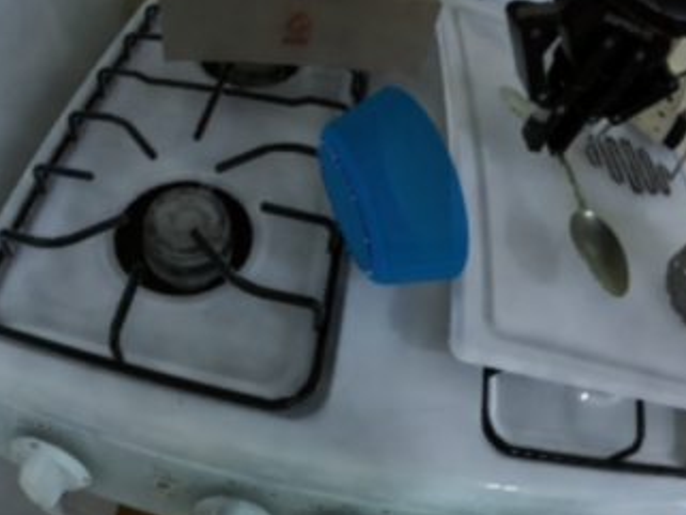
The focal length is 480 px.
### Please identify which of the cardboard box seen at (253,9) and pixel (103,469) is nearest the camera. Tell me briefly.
Looks like pixel (103,469).

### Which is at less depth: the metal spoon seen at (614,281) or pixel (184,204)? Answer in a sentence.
The metal spoon seen at (614,281) sits closer.

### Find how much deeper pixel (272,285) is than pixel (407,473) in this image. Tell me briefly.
Roughly 7.1 cm.

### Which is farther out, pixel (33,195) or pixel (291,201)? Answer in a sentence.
It's pixel (291,201).

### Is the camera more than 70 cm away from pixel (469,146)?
Nope

